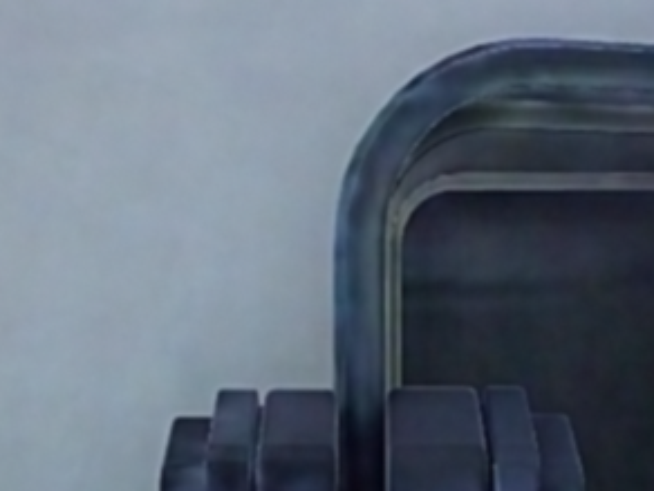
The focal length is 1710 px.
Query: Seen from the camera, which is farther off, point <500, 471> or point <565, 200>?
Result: Point <565, 200>
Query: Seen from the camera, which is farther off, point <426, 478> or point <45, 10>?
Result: Point <45, 10>
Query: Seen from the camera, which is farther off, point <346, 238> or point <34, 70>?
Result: Point <34, 70>
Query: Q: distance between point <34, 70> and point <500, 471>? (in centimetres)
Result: 12.3 centimeters
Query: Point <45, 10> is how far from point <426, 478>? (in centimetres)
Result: 12.3 centimeters
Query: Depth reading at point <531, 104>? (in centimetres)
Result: 21.8 centimeters
